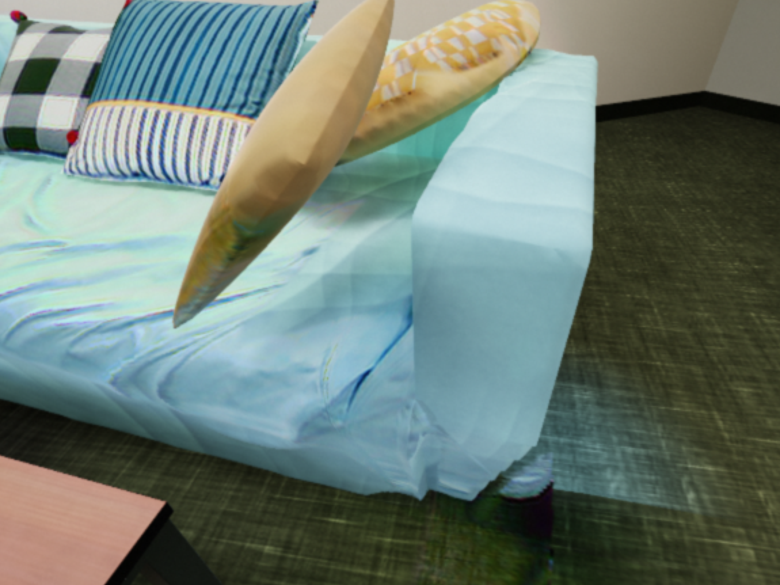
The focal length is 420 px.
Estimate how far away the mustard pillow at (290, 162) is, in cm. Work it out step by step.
Physical span ≈ 6.5 cm
Endpoints: (248, 134), (322, 183)
Apparent span = √((322 - 248)² + (183 - 134)²) = 89 px
Distance from the camera = focal length × physical span / apparent span = 420 × 6.5 / 89 = 30.7 cm
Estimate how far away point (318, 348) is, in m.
0.52
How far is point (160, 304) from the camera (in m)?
0.58
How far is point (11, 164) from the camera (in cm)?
95.1
